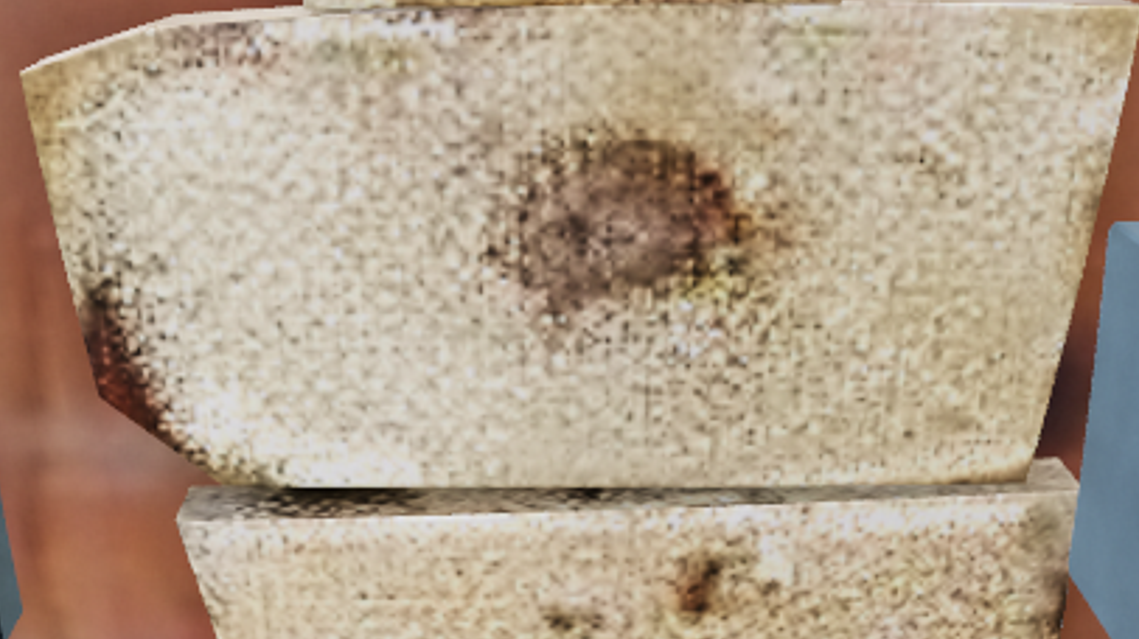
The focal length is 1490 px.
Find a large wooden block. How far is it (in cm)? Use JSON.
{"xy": [730, 334], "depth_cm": 14.2}
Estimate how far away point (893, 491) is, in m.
0.152
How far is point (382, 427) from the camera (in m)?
0.145
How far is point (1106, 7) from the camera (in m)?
0.132
